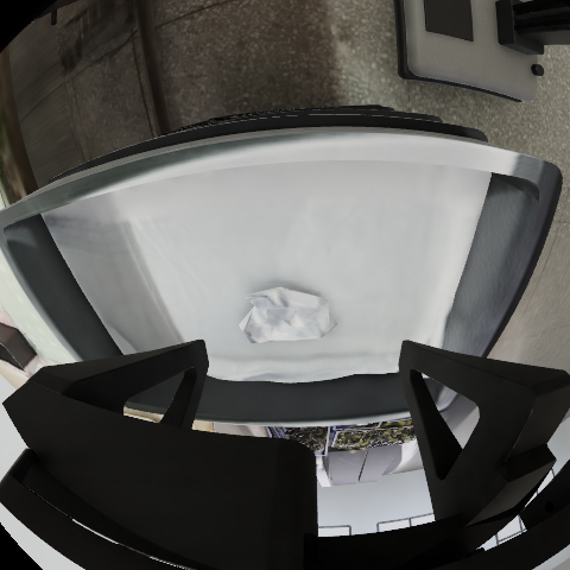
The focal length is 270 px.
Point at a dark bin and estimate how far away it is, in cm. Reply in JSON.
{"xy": [17, 346], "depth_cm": 36.7}
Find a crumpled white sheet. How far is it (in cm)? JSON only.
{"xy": [286, 323], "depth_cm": 28.5}
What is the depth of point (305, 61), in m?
0.650
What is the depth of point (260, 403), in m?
0.303
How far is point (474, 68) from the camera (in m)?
0.479
